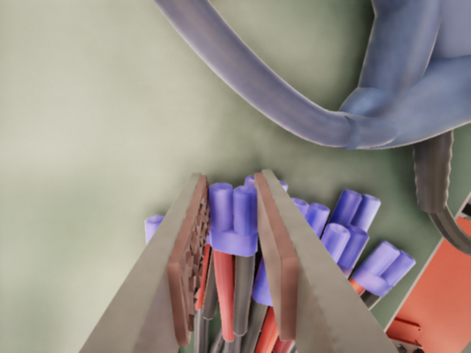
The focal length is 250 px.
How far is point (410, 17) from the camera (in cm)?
6.2
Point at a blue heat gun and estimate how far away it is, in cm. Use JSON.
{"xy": [402, 54], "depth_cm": 6.4}
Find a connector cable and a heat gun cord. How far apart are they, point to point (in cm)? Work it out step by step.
Connector cable: pixel (239, 243), depth ≈ 9.0 cm
Heat gun cord: pixel (454, 236), depth ≈ 9.9 cm
Difference across the image ≈ 8.6 cm
Depth difference = 9.9 - 9.0 = 0.9 cm
Straight-line distance = √(difference across the image² + depth difference²) = √(8.6² + 0.9²) = 8.6 cm
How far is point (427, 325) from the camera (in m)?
0.78
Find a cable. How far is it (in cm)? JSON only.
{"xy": [203, 326], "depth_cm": 12.4}
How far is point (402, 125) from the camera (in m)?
0.07
